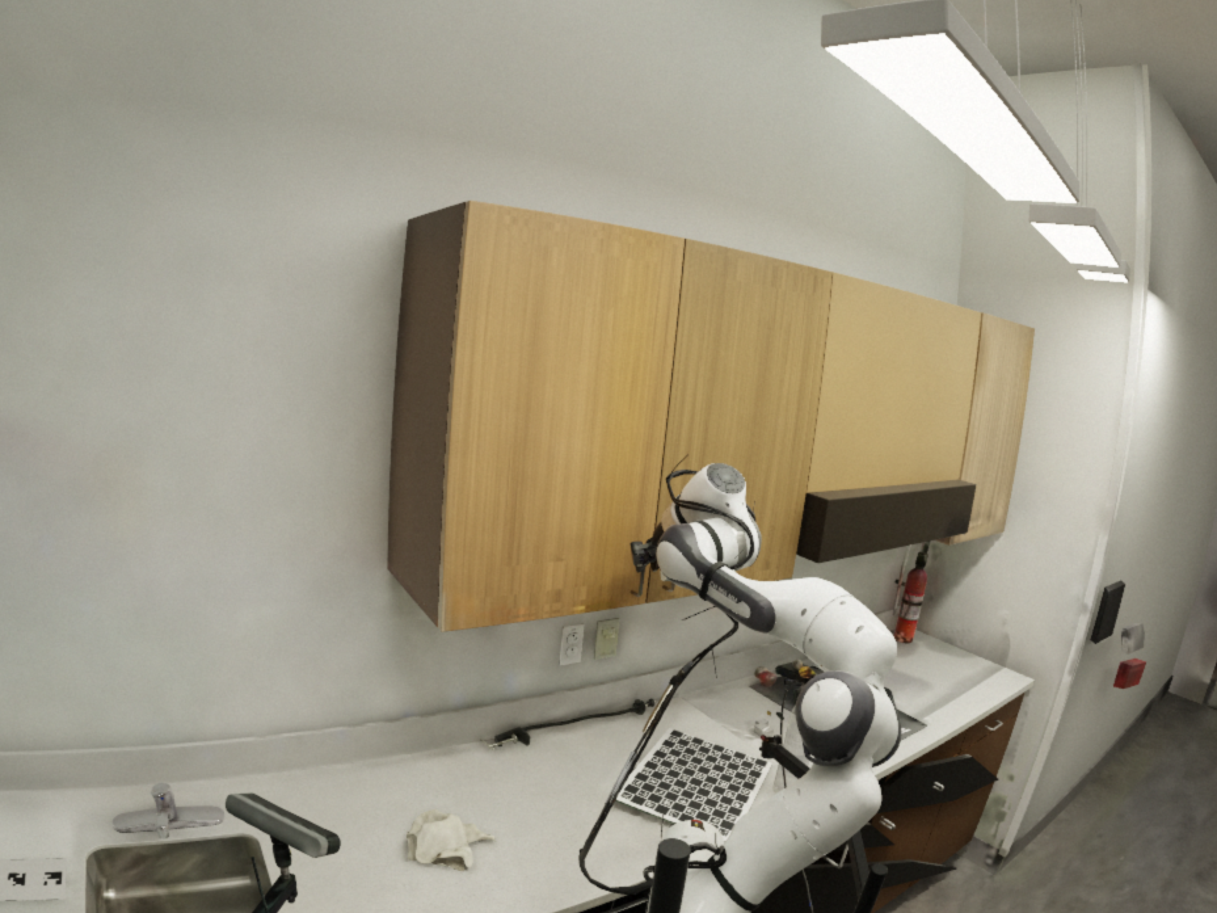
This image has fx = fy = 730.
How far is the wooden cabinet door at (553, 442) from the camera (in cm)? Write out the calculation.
Physical size ≈ 75.8 cm
Edge pixels: (537, 620), (575, 217)
Apparent size = √((575 - 537)² + (620 - 217)²) = 405 px
Depth = focal length × physical size / apparent size = 730 × 75.8 / 405 = 136.6 cm
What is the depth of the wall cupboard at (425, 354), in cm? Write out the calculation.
Physical size ≈ 75.4 cm
Edge pixels: (409, 595), (435, 211)
Apparent size = √((435 - 409)² + (595 - 211)²) = 385 px
Depth = focal length × physical size / apparent size = 730 × 75.4 / 385 = 143.0 cm
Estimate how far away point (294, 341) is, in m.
1.368
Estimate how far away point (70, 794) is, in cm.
119.5
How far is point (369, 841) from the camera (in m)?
1.310
